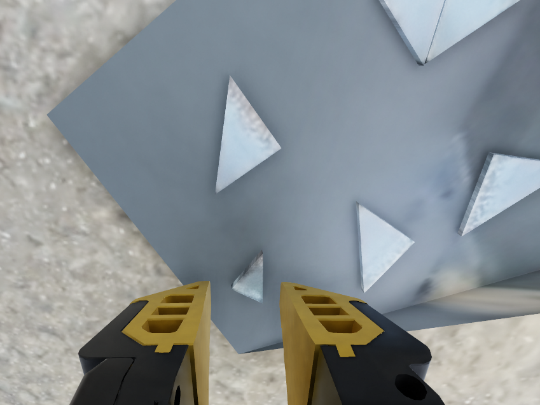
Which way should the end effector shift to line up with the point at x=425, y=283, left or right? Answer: right
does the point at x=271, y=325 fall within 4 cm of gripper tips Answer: Yes
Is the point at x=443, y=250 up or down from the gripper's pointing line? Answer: up
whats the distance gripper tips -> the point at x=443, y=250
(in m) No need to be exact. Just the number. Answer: 0.09
